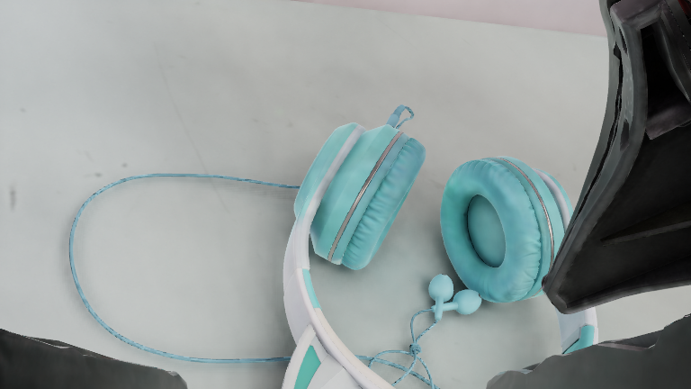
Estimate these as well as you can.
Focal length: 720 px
Can you measure the teal wired earphones @ (444, 284) to the surface at (684, 255)? Give it in mm.
Approx. 177mm.
What is the direct line distance between the surface at (407, 278) and the surface at (370, 89)? Give it in mm.
Approx. 216mm.
Give an estimate of the distance between the surface at (579, 49) and the surface at (606, 66). Give it in mm.
Approx. 37mm.
Could you check which is nearer to the camera, the teal wired earphones @ (444, 284) or the surface at (684, 255)?
The surface at (684, 255).
Which of the two, the surface at (407, 278) or the surface at (606, 66), is further from the camera?
The surface at (606, 66).
The surface at (614, 106) is how far from the camera? Give it in mm.
Approx. 253mm.
Depth of the surface at (456, 171) from the viewer? Give it in mm.
Approx. 441mm.
The surface at (579, 49): less than 400mm from camera? True or false?
False.
